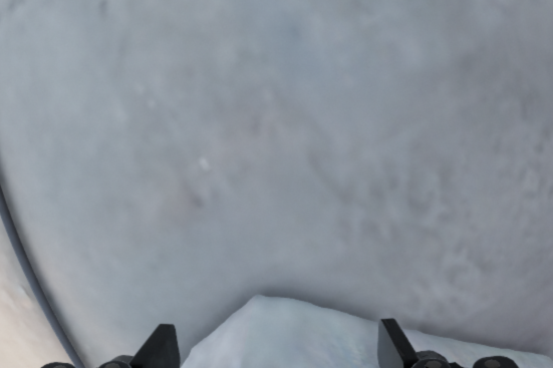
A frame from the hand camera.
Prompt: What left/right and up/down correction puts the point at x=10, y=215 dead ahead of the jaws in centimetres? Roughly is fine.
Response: 17 cm to the left; 5 cm up

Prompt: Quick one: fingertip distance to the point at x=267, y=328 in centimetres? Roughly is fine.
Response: ~1 cm

